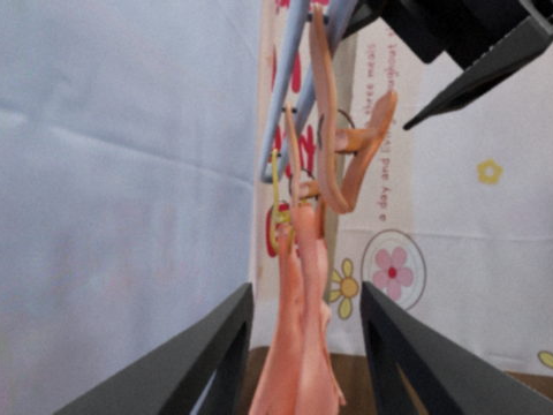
Q1. In image terms, is the point at (357, 21) left of the end effector? Answer yes or no.
A1. No.

Q2. In image terms, is the point at (264, 398) left of the end effector? Answer yes or no.
A2. Yes.

Q3. In image terms, is the point at (485, 73) left of the end effector? Answer yes or no.
A3. No.

Q4. Along the tool's pointing axis, how far past the tip is the orange glove @ (316, 277) in centimeters?
A4. About 0.9 centimetres, forward only.

Q5. Is the white plastic hanger @ (330, 142) less than 10 centimetres from where the fingers end? Answer yes or no.
A5. Yes.

Q6. Given the gripper's current pointing direction, how far ahead of the fingertips is the point at (357, 21) in centimeters?
A6. 12.1 centimetres from the fingertips.

Q7. In the picture from the camera on the wrist, what's the up/down difference between the point at (485, 73) and the gripper's direction line in centimeters?
A7. Nudge it 8.1 centimetres up.

Q8. I need the approach-axis distance from the fingertips to the point at (264, 398). Report lengths in centimeters.
A8. I'd say 1.4 centimetres.

